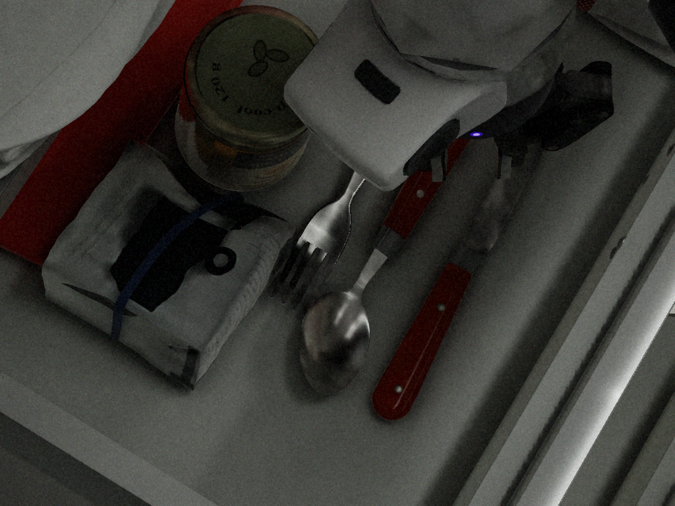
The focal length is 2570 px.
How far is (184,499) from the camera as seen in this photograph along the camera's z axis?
1.202 metres

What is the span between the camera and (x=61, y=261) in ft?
4.185

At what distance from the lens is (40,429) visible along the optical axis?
3.945 feet

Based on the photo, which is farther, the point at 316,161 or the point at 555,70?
the point at 316,161

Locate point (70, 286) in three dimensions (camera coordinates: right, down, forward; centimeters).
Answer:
(-13.3, 1.7, 128.6)

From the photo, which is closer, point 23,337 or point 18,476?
point 18,476

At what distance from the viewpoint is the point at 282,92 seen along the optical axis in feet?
4.210

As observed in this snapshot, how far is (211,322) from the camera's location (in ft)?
4.172

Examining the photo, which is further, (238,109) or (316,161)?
(316,161)

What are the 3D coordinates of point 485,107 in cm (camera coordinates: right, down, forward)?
(6.2, -6.1, 108.0)

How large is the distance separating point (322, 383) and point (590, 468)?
0.945 feet

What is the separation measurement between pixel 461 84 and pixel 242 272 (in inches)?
10.11

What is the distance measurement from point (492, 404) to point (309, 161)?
0.533 ft

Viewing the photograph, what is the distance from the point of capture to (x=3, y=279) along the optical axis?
1.331 meters

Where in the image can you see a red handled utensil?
(340, 350)

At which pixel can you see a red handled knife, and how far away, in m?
[428, 327], 1.345 m

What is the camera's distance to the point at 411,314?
1.356 meters

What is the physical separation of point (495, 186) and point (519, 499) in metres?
0.241

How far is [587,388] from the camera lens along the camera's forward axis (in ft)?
3.968
